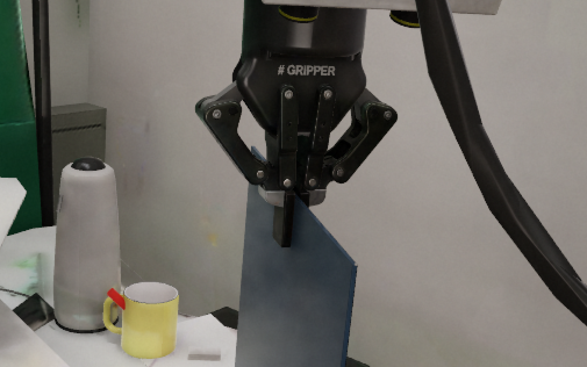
Query: Find the distance between the yellow mug near (147, 332) and the camera.
Result: 1265 mm
Query: Camera-to-pixel (295, 337) range?
Result: 548 mm
Query: hey which is further back, pixel (475, 135) or pixel (94, 174)
Result: pixel (94, 174)
Query: Please tell me the depth of the light grey tapered cylinder near (93, 210) as seen from the camera.
Result: 1292 mm
Query: Report the depth value at pixel (357, 138).
Result: 555 mm
Query: From this vantage point, how far off is pixel (507, 182)?
Result: 208 mm
Query: What's the range from the camera to pixel (81, 95)?
Result: 2441 mm
Query: I'm wondering how far the yellow mug near (147, 332) is from the light grey tapered cylinder near (93, 210).
Result: 198 mm
